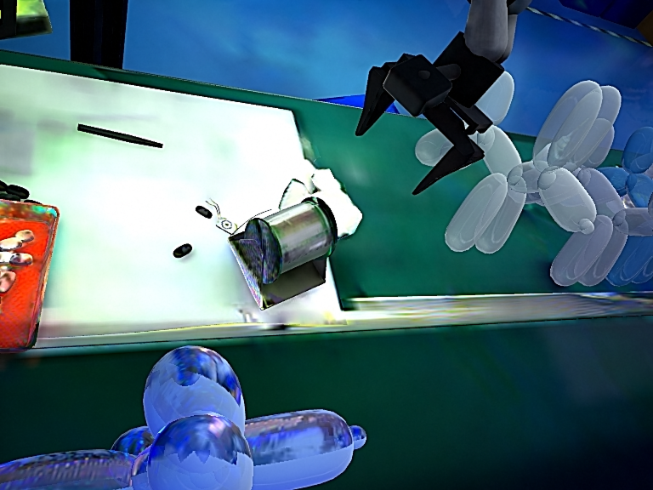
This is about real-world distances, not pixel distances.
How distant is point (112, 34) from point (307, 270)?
753mm

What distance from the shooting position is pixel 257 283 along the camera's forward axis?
0.53 metres

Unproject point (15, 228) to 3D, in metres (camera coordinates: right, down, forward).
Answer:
(-0.295, -0.016, 0.478)

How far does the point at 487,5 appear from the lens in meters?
0.43

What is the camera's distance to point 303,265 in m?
0.57

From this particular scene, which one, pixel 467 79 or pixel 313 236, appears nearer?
pixel 467 79

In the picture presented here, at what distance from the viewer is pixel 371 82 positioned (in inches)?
20.00

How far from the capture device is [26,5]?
1.356ft

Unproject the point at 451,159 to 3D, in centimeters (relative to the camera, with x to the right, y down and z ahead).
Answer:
(11.9, -8.2, 48.4)

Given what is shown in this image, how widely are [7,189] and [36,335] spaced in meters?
0.17

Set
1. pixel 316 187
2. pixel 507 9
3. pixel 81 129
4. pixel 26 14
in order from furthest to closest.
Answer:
pixel 316 187 → pixel 81 129 → pixel 507 9 → pixel 26 14

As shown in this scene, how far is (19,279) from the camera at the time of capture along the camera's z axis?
0.45 meters

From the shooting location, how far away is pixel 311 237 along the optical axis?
0.52 metres

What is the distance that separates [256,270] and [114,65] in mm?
782

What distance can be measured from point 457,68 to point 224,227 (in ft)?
0.97

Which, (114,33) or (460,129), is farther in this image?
(114,33)

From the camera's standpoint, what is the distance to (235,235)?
56.3cm
